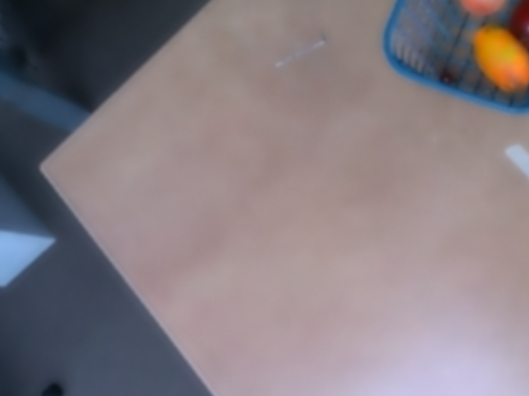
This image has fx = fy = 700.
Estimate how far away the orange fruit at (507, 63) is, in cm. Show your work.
Physical size: about 11.0 cm
Edges: (476, 32), (528, 84)
Apparent size = sqrt((528 - 476)^2 + (84 - 32)^2) = 74 px
Depth = focal length * physical size / apparent size = 700 * 11.0 / 74 = 104.1 cm
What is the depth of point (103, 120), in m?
1.216
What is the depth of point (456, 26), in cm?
109.1
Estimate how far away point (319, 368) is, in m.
1.069
